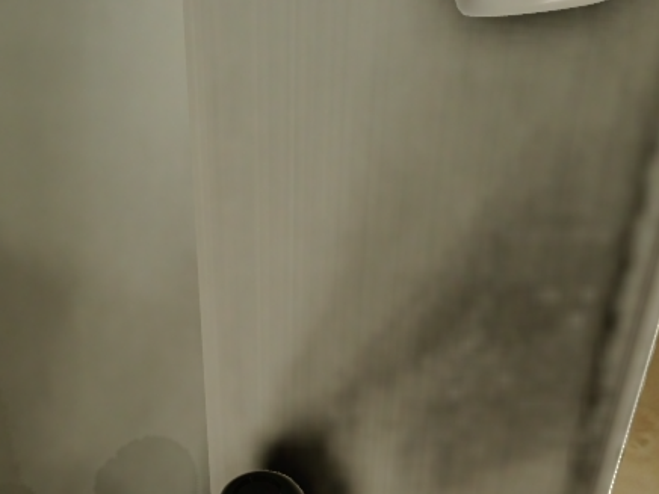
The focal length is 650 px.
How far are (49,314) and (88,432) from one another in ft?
0.055

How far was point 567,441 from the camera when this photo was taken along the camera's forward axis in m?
0.086

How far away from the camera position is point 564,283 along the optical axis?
0.259 ft

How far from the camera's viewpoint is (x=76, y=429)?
67 millimetres

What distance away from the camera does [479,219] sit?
79 millimetres

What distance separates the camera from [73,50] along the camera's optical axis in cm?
5.8

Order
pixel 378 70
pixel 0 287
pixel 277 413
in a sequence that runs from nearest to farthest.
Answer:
pixel 0 287 → pixel 378 70 → pixel 277 413

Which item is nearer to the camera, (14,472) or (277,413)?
(14,472)

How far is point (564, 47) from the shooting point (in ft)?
0.229

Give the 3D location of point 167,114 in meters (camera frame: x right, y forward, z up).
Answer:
(-0.019, 0.075, 0.016)

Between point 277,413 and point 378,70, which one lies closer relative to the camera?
point 378,70

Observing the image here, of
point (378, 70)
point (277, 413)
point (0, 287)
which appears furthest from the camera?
point (277, 413)

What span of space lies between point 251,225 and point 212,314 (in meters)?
0.017

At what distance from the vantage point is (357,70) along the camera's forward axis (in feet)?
0.252

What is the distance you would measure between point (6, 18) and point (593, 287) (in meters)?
0.066

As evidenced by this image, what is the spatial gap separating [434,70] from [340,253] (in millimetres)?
26

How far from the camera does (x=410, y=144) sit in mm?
78

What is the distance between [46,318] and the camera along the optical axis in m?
0.060

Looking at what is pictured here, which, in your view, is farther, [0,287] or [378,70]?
[378,70]

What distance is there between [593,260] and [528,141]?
0.015 metres

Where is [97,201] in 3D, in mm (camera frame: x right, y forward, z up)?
(-24, 65, 5)

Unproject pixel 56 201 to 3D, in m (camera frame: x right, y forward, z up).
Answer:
(-0.026, 0.059, 0.004)
